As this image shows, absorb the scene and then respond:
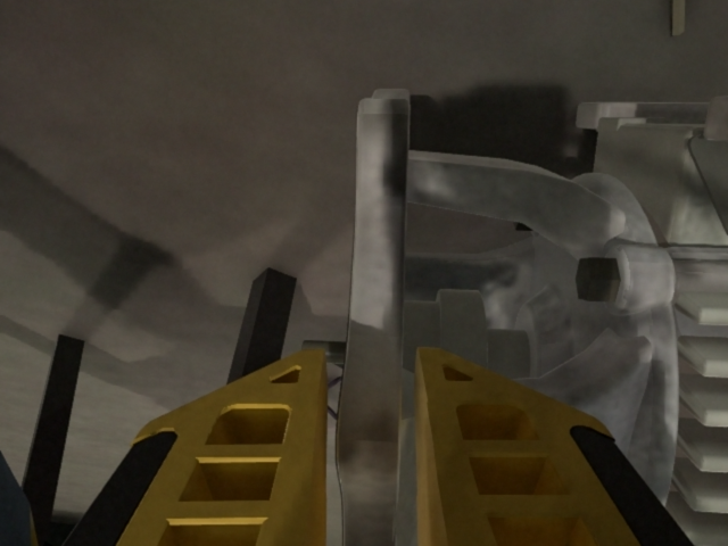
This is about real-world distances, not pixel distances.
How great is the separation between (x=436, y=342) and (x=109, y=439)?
0.851 metres

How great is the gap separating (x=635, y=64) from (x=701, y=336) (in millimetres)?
144

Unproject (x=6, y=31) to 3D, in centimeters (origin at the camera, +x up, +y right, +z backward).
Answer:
(10.8, -16.0, -24.1)

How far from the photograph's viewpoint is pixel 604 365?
142mm

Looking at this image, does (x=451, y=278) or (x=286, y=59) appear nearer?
(x=286, y=59)

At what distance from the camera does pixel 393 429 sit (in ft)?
0.329

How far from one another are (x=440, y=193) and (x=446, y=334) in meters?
0.051

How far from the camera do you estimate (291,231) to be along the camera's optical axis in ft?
1.167

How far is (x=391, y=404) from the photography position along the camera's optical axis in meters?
0.103

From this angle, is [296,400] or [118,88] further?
[118,88]

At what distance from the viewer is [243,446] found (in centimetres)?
7.4

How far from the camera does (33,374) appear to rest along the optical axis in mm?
632

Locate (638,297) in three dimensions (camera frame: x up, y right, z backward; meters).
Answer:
(-0.006, 0.072, -0.142)

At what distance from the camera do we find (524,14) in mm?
218

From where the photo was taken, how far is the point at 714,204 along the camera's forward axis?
6.06 inches

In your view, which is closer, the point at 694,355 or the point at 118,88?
the point at 694,355

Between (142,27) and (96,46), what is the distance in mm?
27
